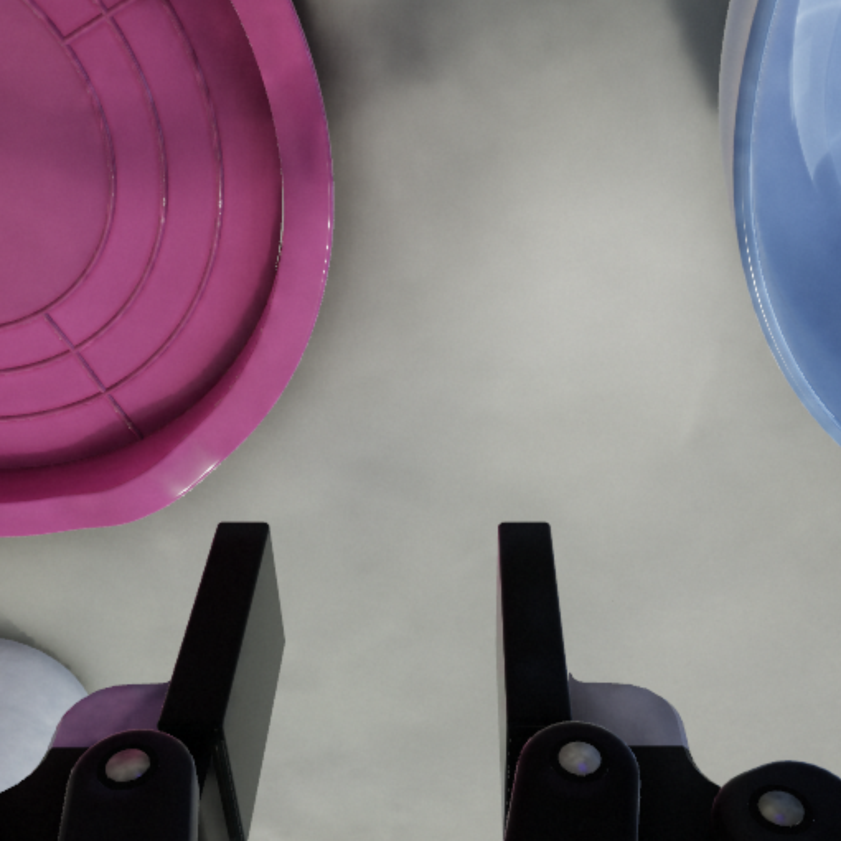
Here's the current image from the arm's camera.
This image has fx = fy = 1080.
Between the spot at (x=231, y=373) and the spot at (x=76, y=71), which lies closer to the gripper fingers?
The spot at (x=231, y=373)
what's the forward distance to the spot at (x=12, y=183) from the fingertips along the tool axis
107 millimetres
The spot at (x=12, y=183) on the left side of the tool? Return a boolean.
True
